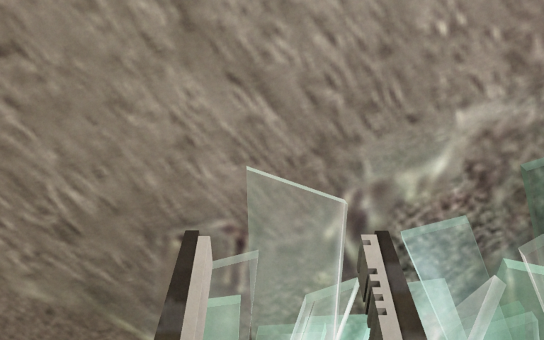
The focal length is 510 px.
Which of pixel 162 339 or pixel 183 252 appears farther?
pixel 183 252

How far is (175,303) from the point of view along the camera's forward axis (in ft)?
0.372

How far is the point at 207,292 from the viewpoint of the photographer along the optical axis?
12.8 cm

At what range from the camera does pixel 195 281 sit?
4.70 inches

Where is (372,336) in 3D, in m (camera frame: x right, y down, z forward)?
(0.023, 0.038, 0.118)

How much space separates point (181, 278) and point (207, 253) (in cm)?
1.0

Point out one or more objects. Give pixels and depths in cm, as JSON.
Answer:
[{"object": "glass strip", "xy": [292, 256], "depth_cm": 15.0}]

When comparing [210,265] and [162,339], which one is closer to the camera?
[162,339]

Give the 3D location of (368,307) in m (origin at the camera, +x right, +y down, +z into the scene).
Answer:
(0.024, 0.034, 0.124)

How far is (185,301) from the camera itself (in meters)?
0.114

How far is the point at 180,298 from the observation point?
0.115 m

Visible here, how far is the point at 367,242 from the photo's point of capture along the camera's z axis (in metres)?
0.131

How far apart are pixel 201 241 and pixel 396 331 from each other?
2.06 inches

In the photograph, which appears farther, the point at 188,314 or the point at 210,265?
the point at 210,265

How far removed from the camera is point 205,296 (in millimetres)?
123

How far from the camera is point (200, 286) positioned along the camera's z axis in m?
0.118

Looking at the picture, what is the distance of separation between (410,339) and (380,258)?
0.077 feet

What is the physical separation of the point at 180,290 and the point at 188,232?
0.78 inches
